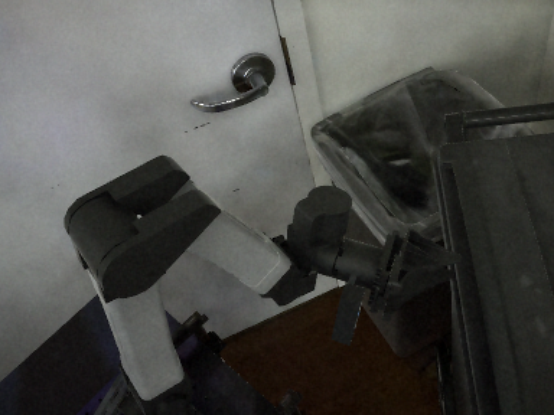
- Give me the range from the camera to the spot at [388, 120]. (Unit: millimetres)
- It's about 1336 mm away.
- If you measured straight from the spot at [419, 258] to the spot at [290, 375] with a ruler, what would you get? (Unit: millimetres)
- roughly 1028 mm
- What is the distance between the camera and the spot at [182, 45]? (Unit: millimetres)
- Depth: 1055 mm.
- depth of the spot at [160, 18]
(Unit: millimetres)
- Maybe 1005 mm.
